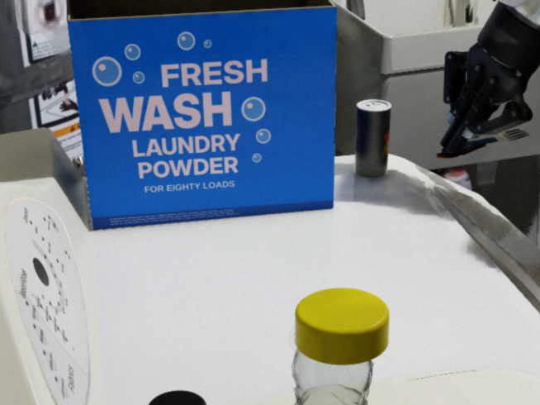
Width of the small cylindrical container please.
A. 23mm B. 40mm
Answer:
B.
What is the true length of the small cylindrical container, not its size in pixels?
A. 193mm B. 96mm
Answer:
B.
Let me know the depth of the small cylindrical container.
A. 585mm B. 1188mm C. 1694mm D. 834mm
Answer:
B.
